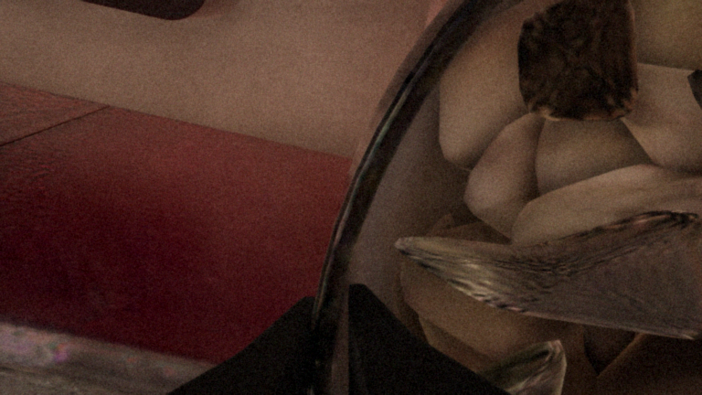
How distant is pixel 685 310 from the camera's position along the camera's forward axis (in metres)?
0.067

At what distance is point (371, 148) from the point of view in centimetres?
7.7

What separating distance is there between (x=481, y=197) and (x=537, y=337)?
0.104ft

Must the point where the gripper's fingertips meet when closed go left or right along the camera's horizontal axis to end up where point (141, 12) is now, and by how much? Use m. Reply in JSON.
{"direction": "left", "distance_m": 0.247}

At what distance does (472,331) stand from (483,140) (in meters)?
0.036

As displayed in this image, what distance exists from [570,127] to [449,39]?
3.3 centimetres

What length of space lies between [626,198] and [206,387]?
0.057 metres

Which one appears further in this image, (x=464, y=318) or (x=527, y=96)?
(x=464, y=318)

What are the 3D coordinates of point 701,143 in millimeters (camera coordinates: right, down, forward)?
(47, -7, 80)

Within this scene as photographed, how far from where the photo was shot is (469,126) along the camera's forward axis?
108 millimetres

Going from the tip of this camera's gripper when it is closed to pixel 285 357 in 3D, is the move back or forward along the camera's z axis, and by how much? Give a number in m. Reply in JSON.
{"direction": "back", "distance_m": 0.038}

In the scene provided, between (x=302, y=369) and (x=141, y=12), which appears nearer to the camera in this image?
(x=302, y=369)

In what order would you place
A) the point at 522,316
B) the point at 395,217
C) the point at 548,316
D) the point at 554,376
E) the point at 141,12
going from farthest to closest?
the point at 141,12
the point at 395,217
the point at 522,316
the point at 554,376
the point at 548,316

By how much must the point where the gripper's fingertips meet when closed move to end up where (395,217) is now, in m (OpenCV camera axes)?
(0.014, -0.018, 0.036)

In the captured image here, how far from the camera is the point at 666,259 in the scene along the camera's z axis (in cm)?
6.5

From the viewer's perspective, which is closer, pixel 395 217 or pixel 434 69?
pixel 434 69

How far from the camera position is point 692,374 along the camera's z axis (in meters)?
0.106

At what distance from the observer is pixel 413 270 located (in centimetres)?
11.3

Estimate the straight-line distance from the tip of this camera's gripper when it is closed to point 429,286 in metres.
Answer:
0.019

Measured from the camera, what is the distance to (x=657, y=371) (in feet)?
0.353

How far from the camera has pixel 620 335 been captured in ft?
0.383

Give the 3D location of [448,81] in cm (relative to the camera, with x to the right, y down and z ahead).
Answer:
(1.7, -2.0, 10.3)

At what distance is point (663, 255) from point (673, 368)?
53 mm

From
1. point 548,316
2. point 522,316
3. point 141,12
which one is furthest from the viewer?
point 141,12

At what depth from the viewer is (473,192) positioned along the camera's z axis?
102 millimetres

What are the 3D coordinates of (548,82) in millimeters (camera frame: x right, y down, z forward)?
(25, -15, 76)

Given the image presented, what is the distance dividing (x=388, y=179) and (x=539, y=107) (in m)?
0.064
